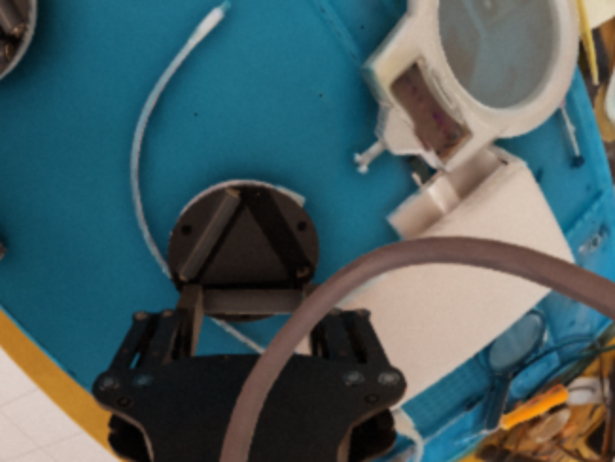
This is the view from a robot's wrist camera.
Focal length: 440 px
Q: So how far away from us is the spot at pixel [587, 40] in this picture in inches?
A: About 8.2 inches.
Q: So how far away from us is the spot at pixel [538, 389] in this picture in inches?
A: About 12.6 inches.
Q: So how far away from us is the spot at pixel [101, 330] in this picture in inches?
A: About 8.4 inches.
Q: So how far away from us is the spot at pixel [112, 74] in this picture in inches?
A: About 6.7 inches.
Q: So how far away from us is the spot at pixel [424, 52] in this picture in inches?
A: About 7.0 inches.
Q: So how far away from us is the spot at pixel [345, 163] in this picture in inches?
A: About 8.3 inches.
